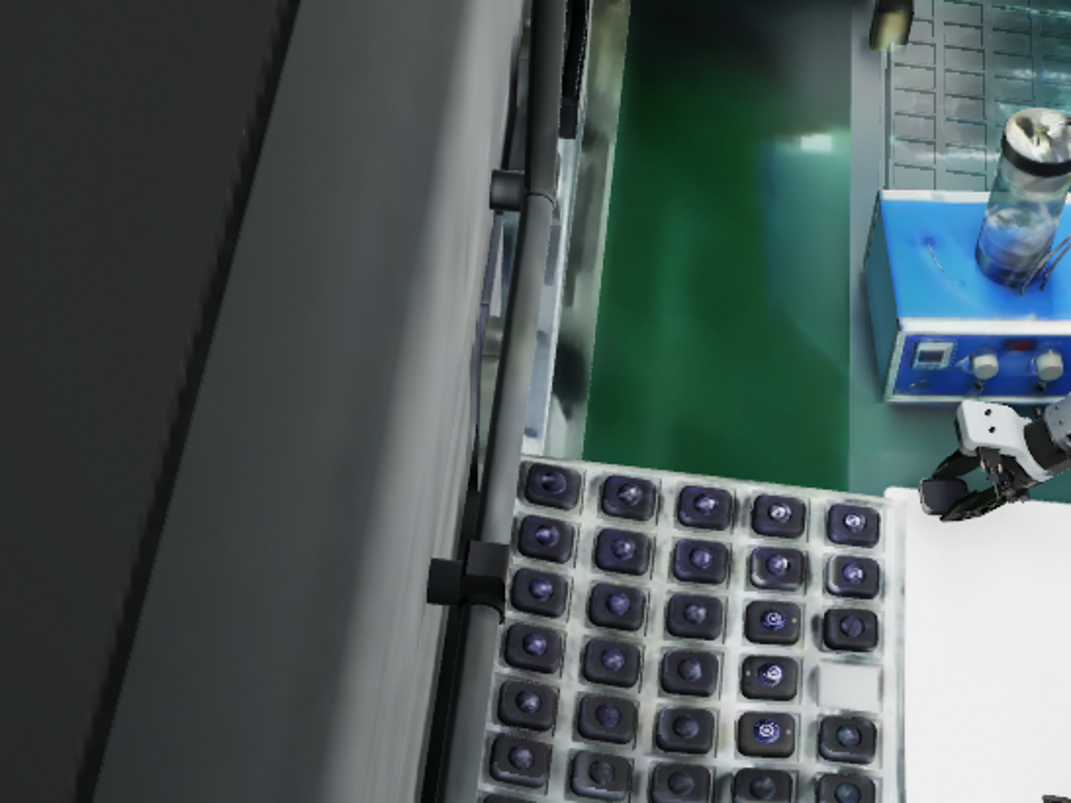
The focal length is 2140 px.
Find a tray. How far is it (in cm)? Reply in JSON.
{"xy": [880, 704], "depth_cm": 185.0}
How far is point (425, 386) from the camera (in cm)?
150.3
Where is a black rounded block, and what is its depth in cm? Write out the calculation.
Position in the image: (854, 635)
Edge pixels: (822, 629), (879, 629)
Size in the image = 879 − 822 = 57 px
Actual size ≈ 5.0 cm
Depth = focal length × actual size ÷ size in the image = 2140 × 5.0 ÷ 57 = 187.7 cm
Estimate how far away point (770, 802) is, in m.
1.769
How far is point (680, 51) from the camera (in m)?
2.521
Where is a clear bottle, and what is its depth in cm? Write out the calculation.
Position in the image: (1017, 198)
Edge pixels: (985, 212), (1056, 231)
Size in the image = √((1056 − 985)² + (231 − 212)²) = 73 px
Actual size ≈ 7.4 cm
Depth = focal length × actual size ÷ size in the image = 2140 × 7.4 ÷ 73 = 216.9 cm
